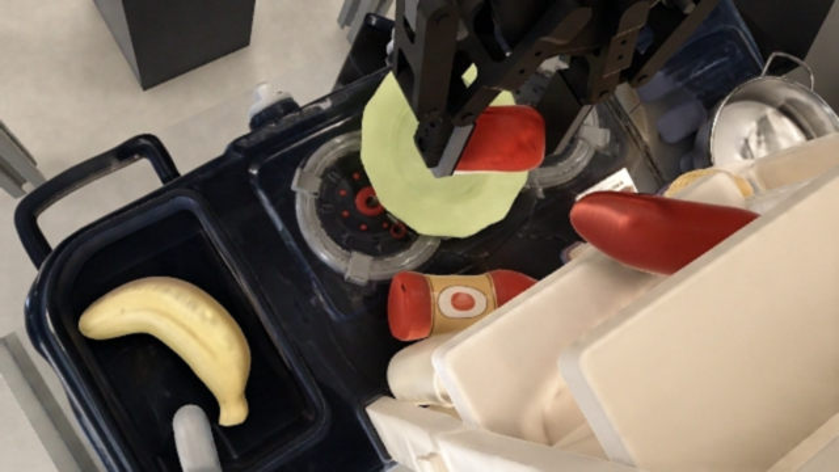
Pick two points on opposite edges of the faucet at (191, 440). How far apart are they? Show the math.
Actual size ≈ 1.6 cm
Edges: (175, 445), (212, 436)
Size in the image = sqrt((212 - 175)^2 + (445 - 436)^2) = 38 px
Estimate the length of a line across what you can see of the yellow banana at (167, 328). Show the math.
Actual size ≈ 7.9 cm
Edges: (110, 291), (246, 380)
Size in the image = sqrt((246 - 110)^2 + (380 - 291)^2) = 163 px
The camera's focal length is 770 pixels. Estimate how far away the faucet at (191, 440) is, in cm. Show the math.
Depth = focal length * actual size / size in the image = 770 * 1.6 / 38 = 32.4 cm
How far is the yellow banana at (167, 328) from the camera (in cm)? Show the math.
Depth = focal length * actual size / size in the image = 770 * 7.9 / 163 = 37.3 cm
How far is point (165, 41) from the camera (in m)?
0.81
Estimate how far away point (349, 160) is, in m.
0.41
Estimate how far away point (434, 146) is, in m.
0.32
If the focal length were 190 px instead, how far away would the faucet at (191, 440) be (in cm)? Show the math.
Depth = focal length * actual size / size in the image = 190 * 1.6 / 38 = 8.0 cm
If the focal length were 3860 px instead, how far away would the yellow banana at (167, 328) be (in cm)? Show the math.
Depth = focal length * actual size / size in the image = 3860 * 7.9 / 163 = 187.1 cm
